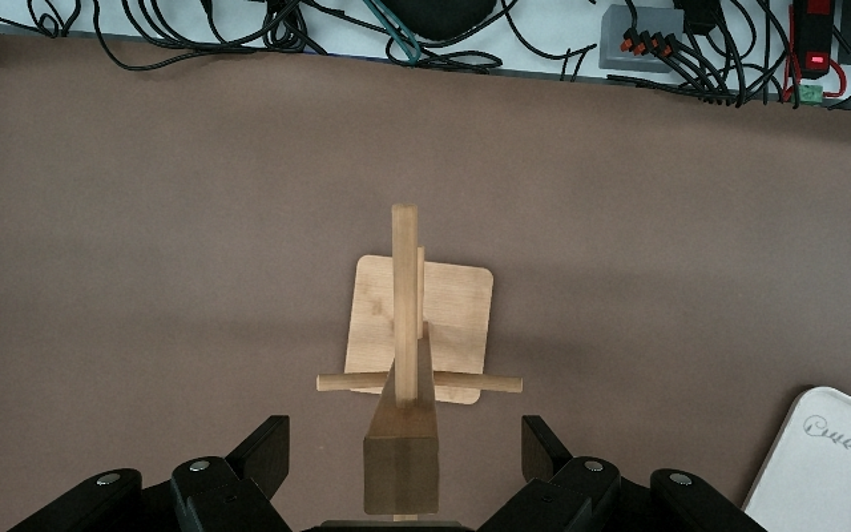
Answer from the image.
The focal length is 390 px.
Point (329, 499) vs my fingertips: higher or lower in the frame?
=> Lower
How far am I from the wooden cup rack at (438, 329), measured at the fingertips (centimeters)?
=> 30.4
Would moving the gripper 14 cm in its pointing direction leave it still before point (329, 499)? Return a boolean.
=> True
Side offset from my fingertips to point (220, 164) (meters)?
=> left: 0.241
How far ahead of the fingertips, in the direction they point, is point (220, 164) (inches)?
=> 12.3
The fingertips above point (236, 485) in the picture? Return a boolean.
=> True
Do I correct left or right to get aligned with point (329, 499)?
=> left
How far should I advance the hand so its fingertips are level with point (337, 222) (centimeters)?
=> 31.4
